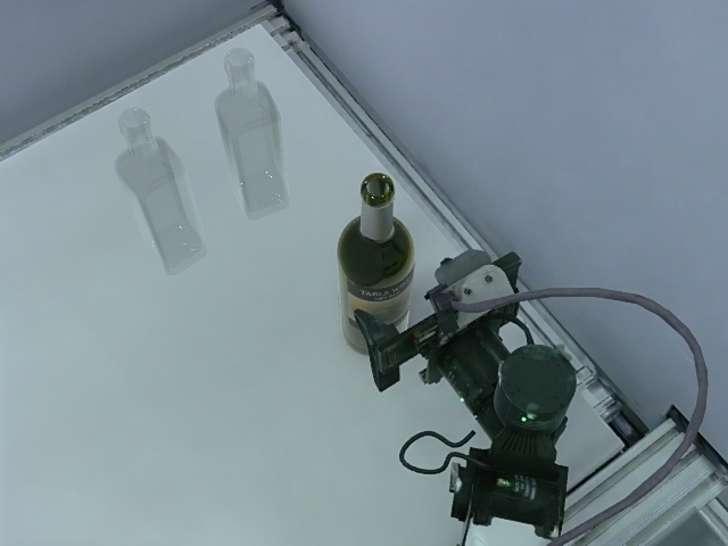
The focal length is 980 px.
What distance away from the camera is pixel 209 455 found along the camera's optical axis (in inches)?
40.29

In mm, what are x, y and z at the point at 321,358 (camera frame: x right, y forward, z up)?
(-47, 1073, -94)

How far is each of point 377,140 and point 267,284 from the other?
0.824ft

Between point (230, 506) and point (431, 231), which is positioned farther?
point (431, 231)

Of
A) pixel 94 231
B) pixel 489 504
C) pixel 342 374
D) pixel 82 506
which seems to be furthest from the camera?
pixel 94 231

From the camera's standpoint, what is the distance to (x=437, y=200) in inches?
46.71

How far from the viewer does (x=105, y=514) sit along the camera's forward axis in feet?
3.264

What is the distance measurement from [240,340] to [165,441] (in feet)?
0.446

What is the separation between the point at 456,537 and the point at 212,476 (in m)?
0.257

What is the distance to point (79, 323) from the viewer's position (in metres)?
1.092

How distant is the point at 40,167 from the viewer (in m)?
1.186

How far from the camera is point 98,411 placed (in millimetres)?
1045

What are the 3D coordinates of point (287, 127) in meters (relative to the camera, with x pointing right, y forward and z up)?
(-0.095, 1.214, 0.179)

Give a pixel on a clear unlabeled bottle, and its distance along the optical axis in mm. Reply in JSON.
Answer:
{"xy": [248, 162], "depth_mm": 1041}

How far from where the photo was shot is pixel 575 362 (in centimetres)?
109.0

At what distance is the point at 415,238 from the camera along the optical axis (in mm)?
1143

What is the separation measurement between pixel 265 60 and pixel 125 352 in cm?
42.6
